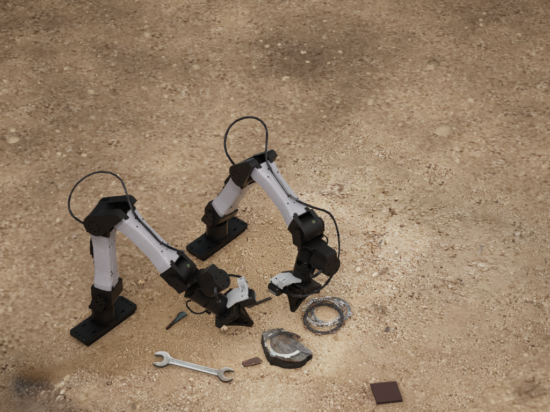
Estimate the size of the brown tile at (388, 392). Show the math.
Real span ≈ 7.0 cm
Edges: (373, 394), (399, 391)
Apparent span = √((399 - 373)² + (394 - 391)²) = 26 px
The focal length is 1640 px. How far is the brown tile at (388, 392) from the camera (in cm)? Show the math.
Distance from the camera = focal length × real span / apparent span = 1640 × 7.0 / 26 = 441.5 cm
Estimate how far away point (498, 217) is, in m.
4.892
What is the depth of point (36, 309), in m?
4.597
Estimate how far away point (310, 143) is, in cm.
518.0
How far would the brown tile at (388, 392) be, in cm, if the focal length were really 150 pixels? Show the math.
Distance from the camera = focal length × real span / apparent span = 150 × 7.0 / 26 = 40.4 cm
